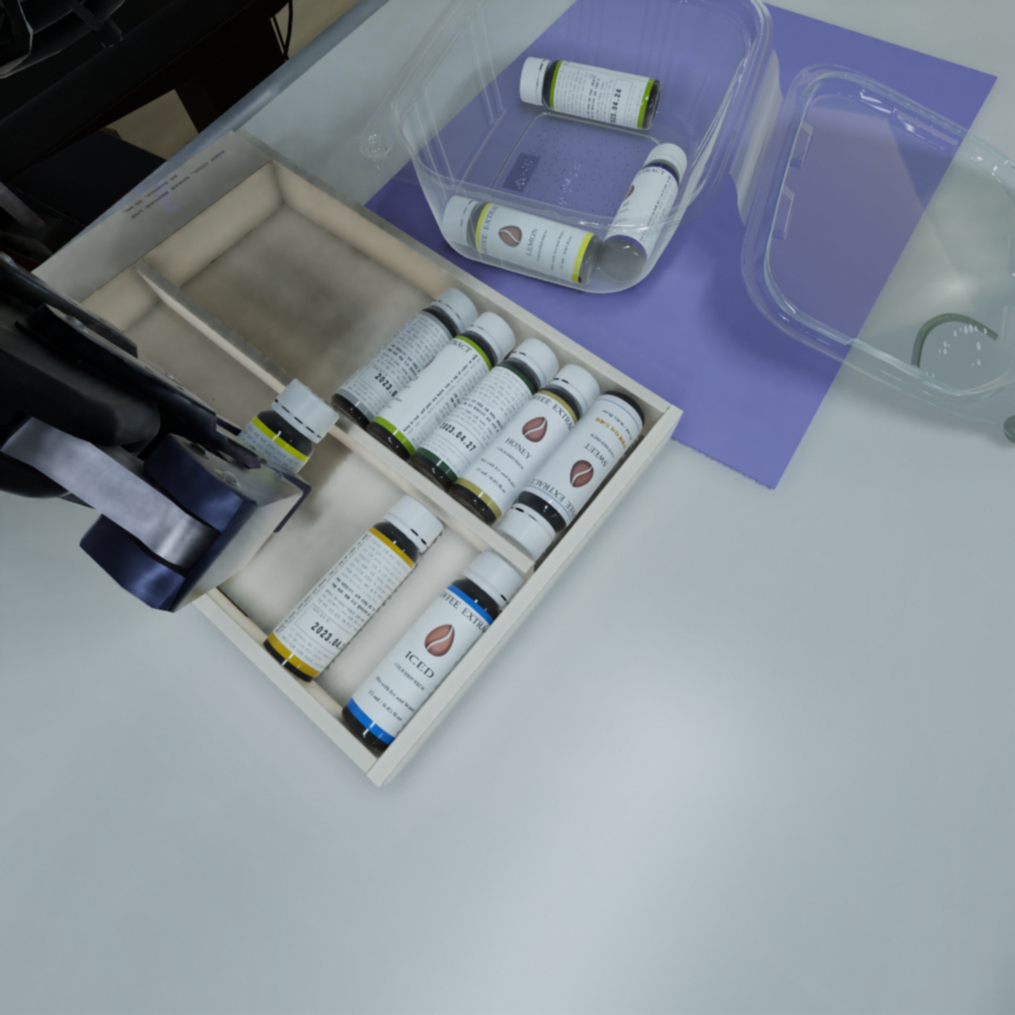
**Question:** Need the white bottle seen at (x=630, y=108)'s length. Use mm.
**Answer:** 66 mm

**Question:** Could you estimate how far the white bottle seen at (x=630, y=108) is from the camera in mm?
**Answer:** 308 mm

